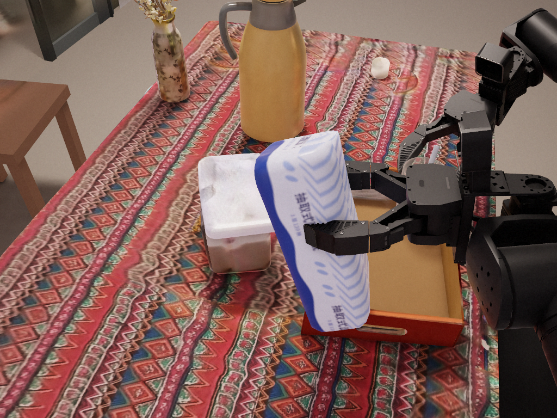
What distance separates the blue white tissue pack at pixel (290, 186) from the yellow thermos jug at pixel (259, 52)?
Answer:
The direct distance between the blue white tissue pack at pixel (290, 186) and the yellow thermos jug at pixel (259, 52) works out to 51.0 cm.
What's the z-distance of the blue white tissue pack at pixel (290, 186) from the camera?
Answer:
Seen from the camera, the blue white tissue pack at pixel (290, 186) lies at a depth of 53.9 cm.
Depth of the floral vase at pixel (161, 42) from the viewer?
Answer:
The floral vase at pixel (161, 42) appears at a camera distance of 110.6 cm.
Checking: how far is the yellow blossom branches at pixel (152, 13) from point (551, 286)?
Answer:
A string stretched from the yellow blossom branches at pixel (152, 13) to point (551, 286) would measure 87.4 cm.
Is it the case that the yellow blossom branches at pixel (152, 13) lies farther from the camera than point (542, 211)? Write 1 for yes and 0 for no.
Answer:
1
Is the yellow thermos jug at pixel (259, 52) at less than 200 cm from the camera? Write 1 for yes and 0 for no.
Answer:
1
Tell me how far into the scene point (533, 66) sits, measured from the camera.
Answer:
The estimated depth of point (533, 66) from the camera is 88.7 cm.
